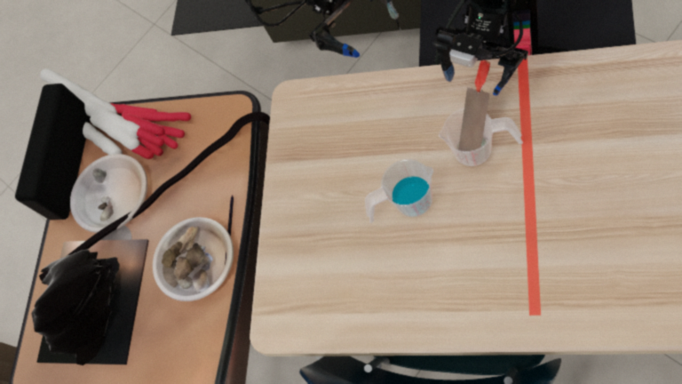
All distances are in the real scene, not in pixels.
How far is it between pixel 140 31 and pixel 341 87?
1509 millimetres

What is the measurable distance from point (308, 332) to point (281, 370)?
0.818 metres

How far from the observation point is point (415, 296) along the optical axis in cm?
140.4

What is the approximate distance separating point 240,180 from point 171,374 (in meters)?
0.416

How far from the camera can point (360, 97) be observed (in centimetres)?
160.8

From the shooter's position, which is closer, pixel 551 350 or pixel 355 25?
pixel 551 350

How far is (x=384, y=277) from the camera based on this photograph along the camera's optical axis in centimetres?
143.5

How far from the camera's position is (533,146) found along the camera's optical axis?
1461mm

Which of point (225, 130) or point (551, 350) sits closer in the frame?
point (551, 350)

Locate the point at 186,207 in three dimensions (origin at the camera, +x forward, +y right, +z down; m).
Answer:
(1.606, -0.328, 0.033)

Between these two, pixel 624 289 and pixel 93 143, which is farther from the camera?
pixel 93 143

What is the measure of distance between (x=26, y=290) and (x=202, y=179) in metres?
1.247

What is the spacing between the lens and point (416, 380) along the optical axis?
5.045 feet

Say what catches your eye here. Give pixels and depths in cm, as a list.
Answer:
- metal strip (471, 100): 141.4 cm
- clear measuring cup (402, 178): 147.1 cm

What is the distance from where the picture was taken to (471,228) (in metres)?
1.428

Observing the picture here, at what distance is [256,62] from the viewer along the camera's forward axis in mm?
2673

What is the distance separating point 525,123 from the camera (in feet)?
4.870

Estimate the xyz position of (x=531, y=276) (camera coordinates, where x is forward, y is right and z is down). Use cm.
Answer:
(136.2, 34.2, 15.2)
